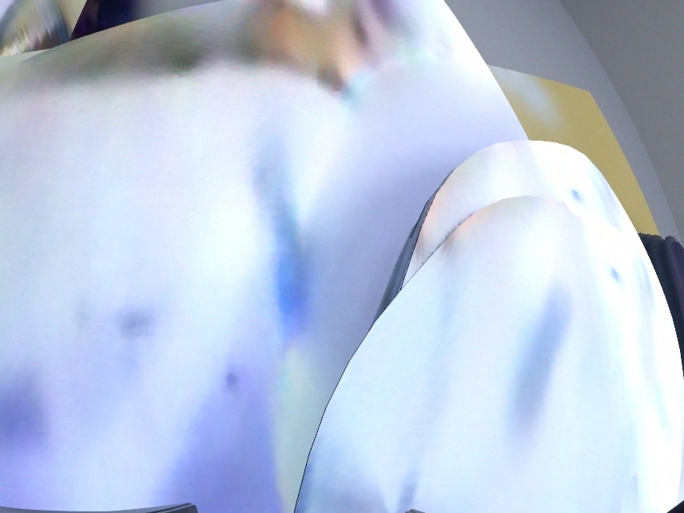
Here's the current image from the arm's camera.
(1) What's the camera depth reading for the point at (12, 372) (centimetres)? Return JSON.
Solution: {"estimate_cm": 11.2}
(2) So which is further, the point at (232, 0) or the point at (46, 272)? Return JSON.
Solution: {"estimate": "point at (232, 0)"}
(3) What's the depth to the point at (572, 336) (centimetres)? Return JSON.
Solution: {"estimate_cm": 16.7}
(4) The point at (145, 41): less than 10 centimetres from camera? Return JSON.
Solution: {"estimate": false}
